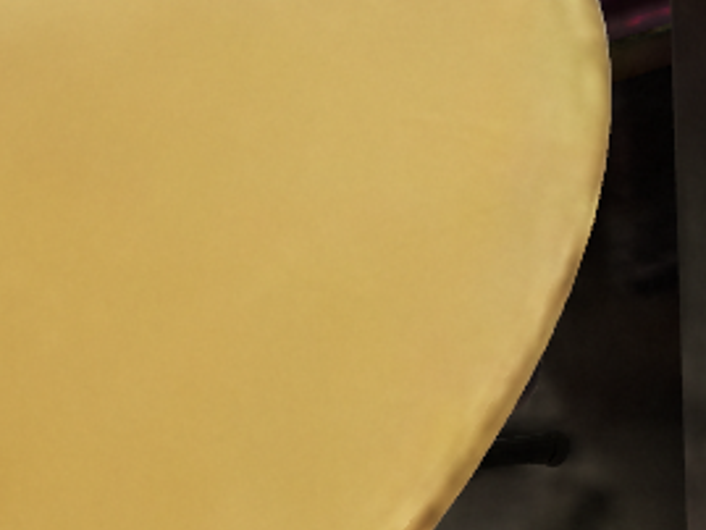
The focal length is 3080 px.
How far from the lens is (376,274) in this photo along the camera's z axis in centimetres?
48.5

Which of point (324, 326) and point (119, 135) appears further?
point (119, 135)

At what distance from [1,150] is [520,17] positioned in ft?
0.296

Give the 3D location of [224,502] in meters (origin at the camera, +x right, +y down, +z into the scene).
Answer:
(-0.019, 0.035, 0.459)

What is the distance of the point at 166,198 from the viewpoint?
50.5 centimetres

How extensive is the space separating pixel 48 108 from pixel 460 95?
0.072 metres

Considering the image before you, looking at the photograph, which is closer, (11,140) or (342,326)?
(342,326)

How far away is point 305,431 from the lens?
0.466 m

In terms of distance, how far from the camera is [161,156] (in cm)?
51.2

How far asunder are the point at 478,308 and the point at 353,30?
0.070 metres

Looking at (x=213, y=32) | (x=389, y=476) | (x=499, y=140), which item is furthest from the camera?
(x=213, y=32)

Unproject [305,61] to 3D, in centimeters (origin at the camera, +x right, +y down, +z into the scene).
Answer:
(-0.8, -3.4, 52.1)

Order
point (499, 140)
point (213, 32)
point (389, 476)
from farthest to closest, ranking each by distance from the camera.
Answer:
1. point (213, 32)
2. point (499, 140)
3. point (389, 476)

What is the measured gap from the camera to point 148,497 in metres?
0.462

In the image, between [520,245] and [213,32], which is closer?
[520,245]

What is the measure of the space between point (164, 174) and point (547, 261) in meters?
0.069

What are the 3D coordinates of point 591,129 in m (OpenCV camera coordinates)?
(0.039, -0.022, 0.497)

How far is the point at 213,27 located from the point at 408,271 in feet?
0.236

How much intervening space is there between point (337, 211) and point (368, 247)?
0.010m

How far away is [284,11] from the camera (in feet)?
1.743

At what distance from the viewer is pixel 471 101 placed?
506mm

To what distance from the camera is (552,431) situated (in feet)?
5.556

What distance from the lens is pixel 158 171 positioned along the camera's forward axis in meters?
0.510
